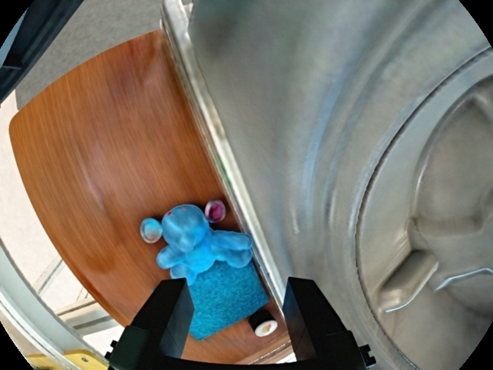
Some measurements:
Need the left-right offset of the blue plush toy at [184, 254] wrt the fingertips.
Left: 4.5 cm.
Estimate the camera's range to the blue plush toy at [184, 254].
14.2 cm.
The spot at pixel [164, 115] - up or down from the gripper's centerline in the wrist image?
Up.
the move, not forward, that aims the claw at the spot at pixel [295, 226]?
Right: 3.0 cm; up: 2.6 cm.
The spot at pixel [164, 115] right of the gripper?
No.
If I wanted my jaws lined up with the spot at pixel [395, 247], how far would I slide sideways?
Right: 12.8 cm.
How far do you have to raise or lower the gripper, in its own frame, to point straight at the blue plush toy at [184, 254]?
Down: 1.8 cm.
